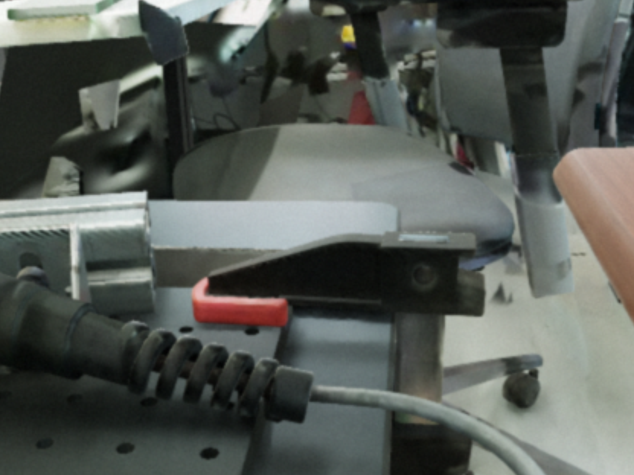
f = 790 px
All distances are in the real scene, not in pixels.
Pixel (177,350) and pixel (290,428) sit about 5.1cm from each other.
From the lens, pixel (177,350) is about 22.9cm away.
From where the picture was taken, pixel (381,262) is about 28.5cm away.
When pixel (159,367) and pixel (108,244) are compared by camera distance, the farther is pixel (108,244).
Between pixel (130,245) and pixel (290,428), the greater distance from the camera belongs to pixel (130,245).
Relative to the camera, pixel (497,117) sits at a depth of 136.2cm.
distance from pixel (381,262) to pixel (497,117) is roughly 112.9cm
